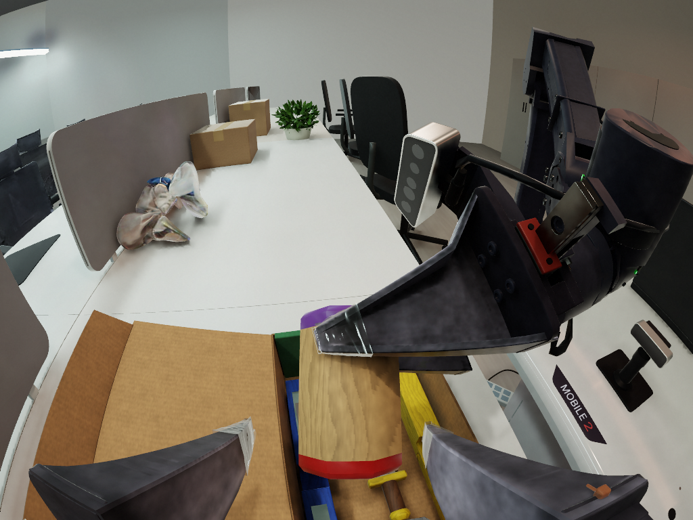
1. wrist cam says up or down from the gripper's centerline for the surface at (589, 425)?
down
2. Euclidean distance, fingertips → the surface at (494, 424) (centimeters)?
29.5 centimeters
3. Horizontal alignment with the surface at (436, 263) requires moving which way, left or right?
right
4. If the hand keeps moving straight where it points, how far until the fingertips are level with the surface at (589, 425) (centimeters)?
14.8 centimeters
5. Estimate the distance between the camera and the surface at (436, 263). (in centimeters)
10.8 centimeters
